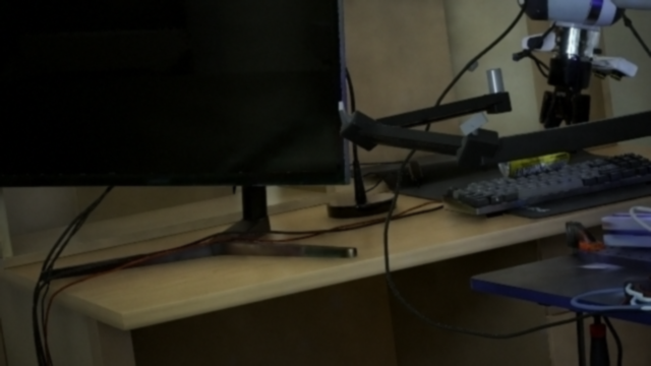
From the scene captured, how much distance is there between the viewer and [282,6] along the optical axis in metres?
2.703

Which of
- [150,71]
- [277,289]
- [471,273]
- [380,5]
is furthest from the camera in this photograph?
[380,5]

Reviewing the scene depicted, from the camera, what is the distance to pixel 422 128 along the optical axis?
368.6 cm

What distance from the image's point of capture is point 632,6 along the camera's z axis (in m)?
2.561

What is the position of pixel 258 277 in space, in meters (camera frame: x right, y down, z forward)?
(-0.096, 0.136, 2.722)

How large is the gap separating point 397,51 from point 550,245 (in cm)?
72.8

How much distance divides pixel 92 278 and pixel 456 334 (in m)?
0.764

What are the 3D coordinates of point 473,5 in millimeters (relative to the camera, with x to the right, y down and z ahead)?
(296, -355, 3779)

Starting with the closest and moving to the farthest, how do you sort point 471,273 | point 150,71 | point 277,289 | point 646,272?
point 646,272
point 277,289
point 150,71
point 471,273

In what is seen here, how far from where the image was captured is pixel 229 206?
3.363 meters

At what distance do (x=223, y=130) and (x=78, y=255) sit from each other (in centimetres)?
47.6

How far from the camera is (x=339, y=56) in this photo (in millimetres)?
2632

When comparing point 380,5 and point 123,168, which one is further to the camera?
point 380,5

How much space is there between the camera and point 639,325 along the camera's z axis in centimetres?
314.5

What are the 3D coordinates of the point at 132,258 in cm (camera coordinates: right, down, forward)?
(-29.9, 11.7, 292.6)

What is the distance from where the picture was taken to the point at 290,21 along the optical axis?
2.694 metres

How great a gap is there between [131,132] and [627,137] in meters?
1.000

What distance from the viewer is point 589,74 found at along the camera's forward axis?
129.69 inches

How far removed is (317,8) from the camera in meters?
2.655

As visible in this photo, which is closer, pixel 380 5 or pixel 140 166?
pixel 140 166

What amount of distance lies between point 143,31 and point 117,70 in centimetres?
8.0

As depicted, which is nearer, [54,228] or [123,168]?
[123,168]

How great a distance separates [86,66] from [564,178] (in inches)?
30.80
